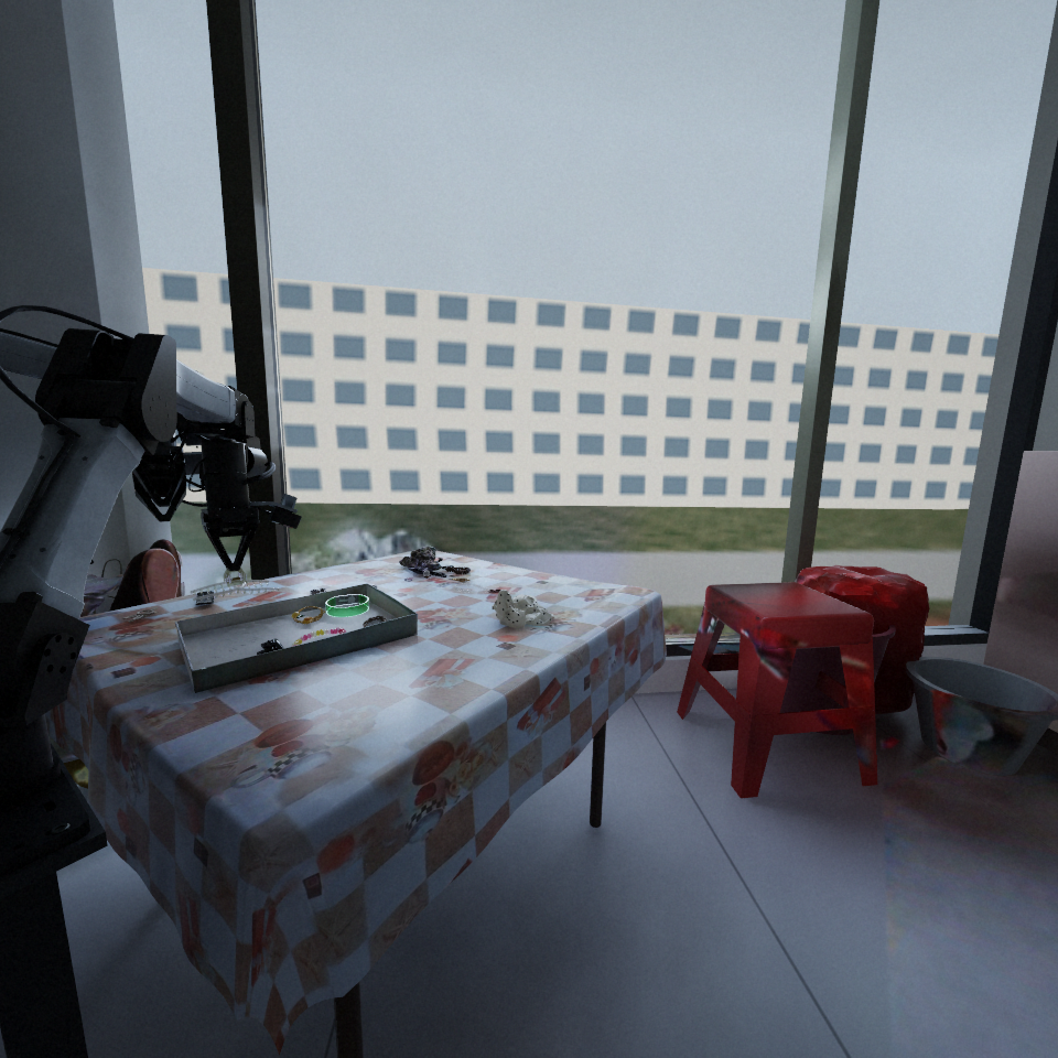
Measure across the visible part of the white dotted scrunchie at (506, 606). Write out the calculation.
Real size ≈ 10.9 cm
Edge pixels: (493, 605), (553, 618)
Size in pixels = √((553 − 493)² + (618 − 605)²) = 61 px
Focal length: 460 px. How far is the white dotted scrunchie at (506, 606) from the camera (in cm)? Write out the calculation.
Depth = focal length × real size / size in pixels = 460 × 10.9 / 61 = 82.2 cm
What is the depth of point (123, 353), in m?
0.526
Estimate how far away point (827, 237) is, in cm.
157.4
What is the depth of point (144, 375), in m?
0.489
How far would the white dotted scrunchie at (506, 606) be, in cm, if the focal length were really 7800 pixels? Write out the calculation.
Depth = focal length × real size / size in pixels = 7800 × 10.9 / 61 = 1393.8 cm
